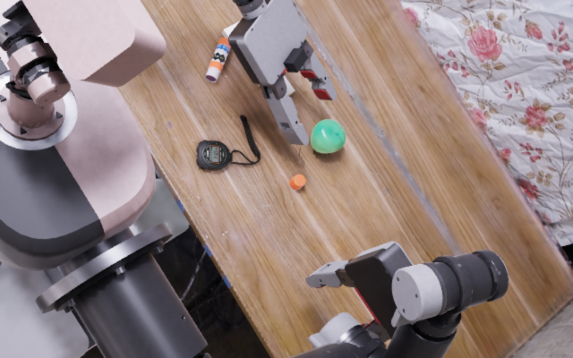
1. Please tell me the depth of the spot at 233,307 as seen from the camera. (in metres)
approx. 2.11 m
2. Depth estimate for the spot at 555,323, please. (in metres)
approx. 1.46 m
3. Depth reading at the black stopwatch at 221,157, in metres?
approx. 1.28 m
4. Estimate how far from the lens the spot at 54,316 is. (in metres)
approx. 1.10 m
